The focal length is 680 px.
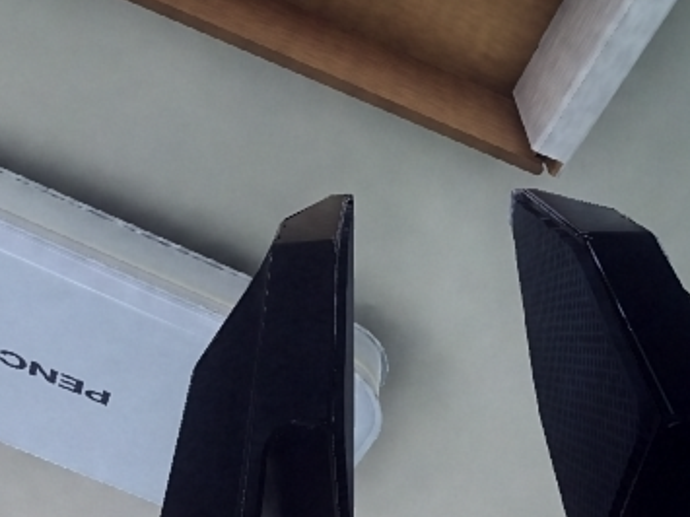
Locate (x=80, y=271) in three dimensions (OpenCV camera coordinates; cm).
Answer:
(-7.0, 0.3, 17.7)

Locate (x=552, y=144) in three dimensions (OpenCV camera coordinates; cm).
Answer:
(4.2, -2.3, 14.5)

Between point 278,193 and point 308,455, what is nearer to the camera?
point 308,455

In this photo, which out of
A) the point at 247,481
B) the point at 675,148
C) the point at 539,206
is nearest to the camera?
the point at 247,481

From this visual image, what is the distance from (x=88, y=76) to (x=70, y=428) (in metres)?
0.105

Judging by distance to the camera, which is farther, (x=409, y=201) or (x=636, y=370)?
(x=409, y=201)

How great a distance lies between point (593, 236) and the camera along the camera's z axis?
74 mm

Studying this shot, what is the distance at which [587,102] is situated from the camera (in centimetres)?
14.0

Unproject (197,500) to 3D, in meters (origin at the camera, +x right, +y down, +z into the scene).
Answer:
(-0.013, 0.021, 0.058)

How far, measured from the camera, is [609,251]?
0.072m

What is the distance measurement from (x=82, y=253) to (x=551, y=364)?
134 mm

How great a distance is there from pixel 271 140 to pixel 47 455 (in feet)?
0.415

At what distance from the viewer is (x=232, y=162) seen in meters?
0.193

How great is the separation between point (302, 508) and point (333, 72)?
100mm

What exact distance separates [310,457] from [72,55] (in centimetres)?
15.8

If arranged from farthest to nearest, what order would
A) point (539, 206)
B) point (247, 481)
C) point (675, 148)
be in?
point (675, 148) → point (539, 206) → point (247, 481)

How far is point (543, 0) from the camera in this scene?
0.532 ft

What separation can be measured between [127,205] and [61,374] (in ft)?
0.176

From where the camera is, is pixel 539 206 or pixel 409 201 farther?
pixel 409 201

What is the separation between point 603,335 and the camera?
6.5cm

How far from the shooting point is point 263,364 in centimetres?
6.1

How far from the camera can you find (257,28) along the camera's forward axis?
14.6 centimetres

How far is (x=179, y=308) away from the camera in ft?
0.592
